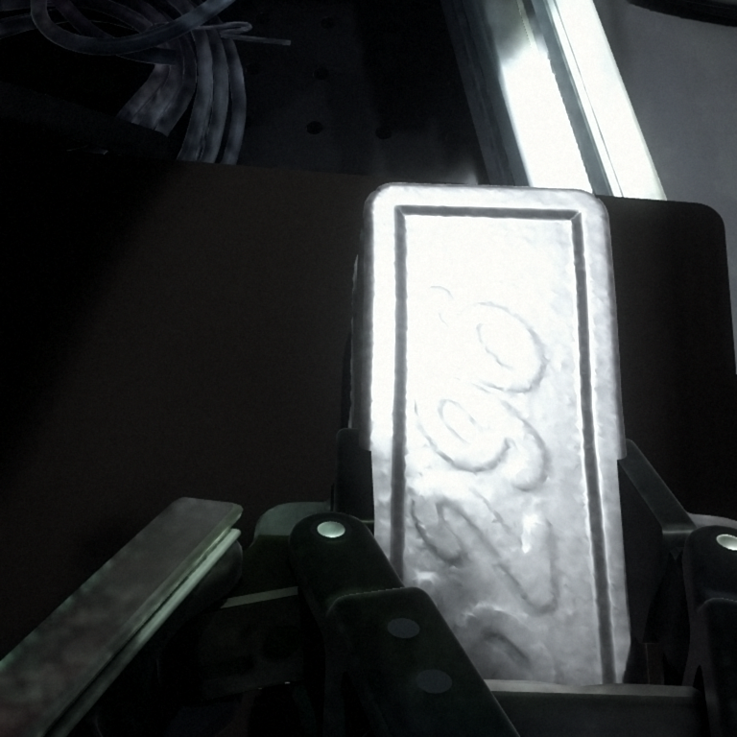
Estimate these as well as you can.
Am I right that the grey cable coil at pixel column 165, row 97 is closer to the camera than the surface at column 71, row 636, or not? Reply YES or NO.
NO
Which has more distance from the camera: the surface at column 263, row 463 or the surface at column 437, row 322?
The surface at column 263, row 463
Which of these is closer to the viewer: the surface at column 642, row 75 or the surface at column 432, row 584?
The surface at column 432, row 584
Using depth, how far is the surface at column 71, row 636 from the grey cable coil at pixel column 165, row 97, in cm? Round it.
Around 24 cm
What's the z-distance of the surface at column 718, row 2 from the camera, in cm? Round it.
Around 34 cm
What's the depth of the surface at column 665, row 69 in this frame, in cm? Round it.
Around 34 cm
